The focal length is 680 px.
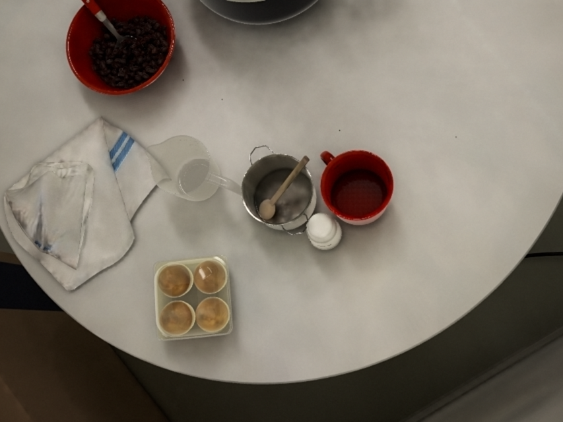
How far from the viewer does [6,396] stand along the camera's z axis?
1175mm

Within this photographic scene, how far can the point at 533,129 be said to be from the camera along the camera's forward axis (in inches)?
36.07

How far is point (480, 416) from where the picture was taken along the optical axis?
117.0 cm

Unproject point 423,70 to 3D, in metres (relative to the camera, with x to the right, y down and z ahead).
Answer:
(0.198, -0.196, 0.953)

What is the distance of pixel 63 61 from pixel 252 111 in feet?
1.007

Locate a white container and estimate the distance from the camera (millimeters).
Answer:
[323,231], 865 millimeters

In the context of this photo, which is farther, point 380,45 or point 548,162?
point 380,45

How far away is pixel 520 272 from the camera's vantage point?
1612 millimetres

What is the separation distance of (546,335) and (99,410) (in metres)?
1.005

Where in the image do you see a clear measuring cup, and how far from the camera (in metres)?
[197,177], 0.975 metres

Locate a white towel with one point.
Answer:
(62, 221)

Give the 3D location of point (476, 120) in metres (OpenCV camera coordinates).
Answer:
(0.266, -0.123, 0.930)

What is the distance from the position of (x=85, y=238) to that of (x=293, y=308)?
1.038 ft

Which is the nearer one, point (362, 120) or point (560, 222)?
point (362, 120)

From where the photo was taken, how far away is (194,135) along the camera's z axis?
98.8cm

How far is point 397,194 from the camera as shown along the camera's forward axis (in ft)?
3.050

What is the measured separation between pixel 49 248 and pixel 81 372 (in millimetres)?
574

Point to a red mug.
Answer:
[342,187]

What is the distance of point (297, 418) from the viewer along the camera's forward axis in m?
1.636

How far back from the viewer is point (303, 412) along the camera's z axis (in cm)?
163.6

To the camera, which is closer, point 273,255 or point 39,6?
point 273,255
